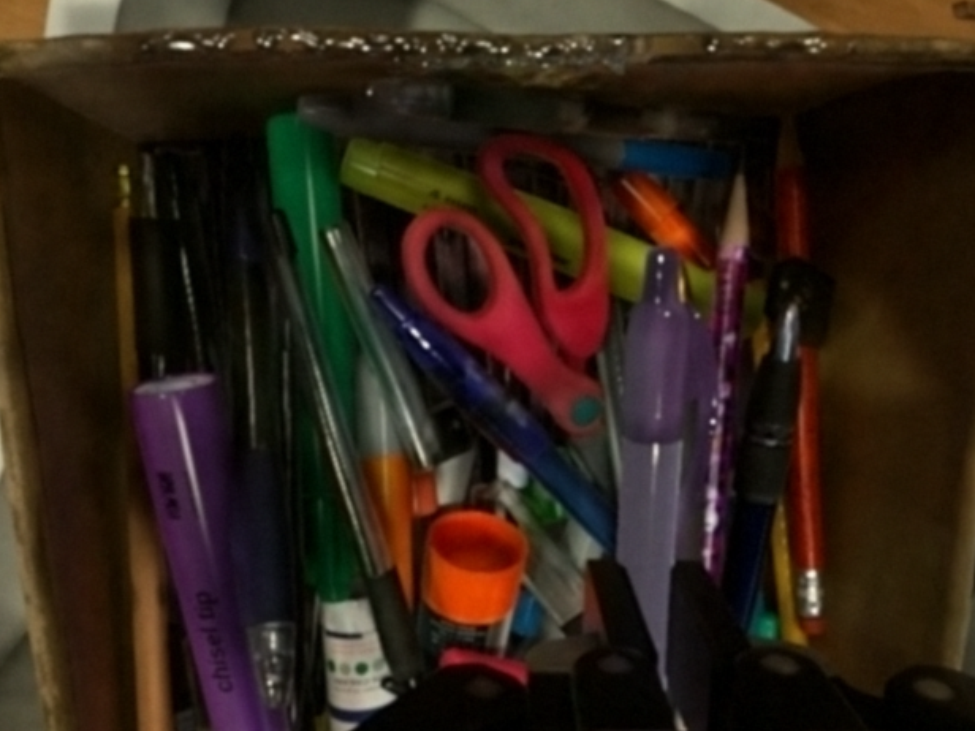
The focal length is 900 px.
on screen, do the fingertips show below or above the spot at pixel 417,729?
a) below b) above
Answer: b
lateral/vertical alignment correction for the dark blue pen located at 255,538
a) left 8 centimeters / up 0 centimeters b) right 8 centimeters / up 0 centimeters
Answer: a
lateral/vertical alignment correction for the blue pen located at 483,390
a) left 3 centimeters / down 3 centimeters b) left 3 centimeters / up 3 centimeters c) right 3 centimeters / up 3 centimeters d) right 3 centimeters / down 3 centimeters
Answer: b
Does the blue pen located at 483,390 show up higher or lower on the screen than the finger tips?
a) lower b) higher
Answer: b
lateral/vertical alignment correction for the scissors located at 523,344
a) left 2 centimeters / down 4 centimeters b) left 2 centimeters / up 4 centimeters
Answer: b
